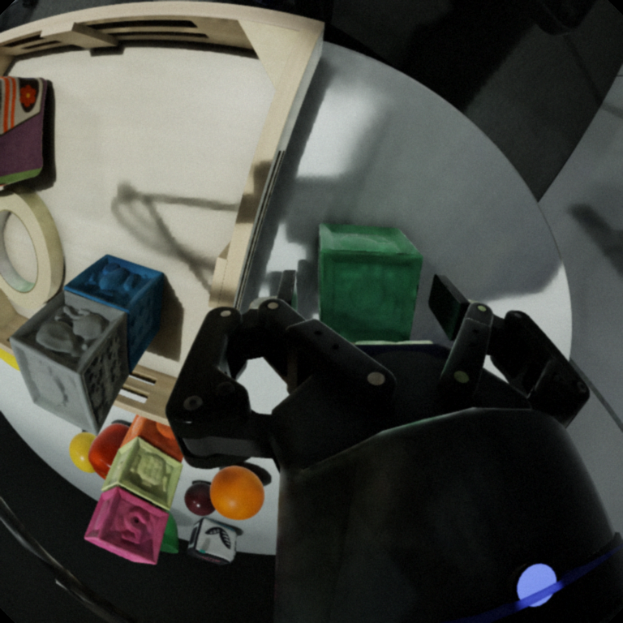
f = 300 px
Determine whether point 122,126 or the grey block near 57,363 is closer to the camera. the grey block near 57,363
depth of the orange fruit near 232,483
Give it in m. roughly 0.289 meters
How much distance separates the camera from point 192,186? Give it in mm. roughly 164 millimeters
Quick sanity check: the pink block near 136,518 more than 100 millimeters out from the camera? yep
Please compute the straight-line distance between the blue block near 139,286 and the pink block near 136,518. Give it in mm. roughly 188 millimeters
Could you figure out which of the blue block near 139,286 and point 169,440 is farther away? point 169,440
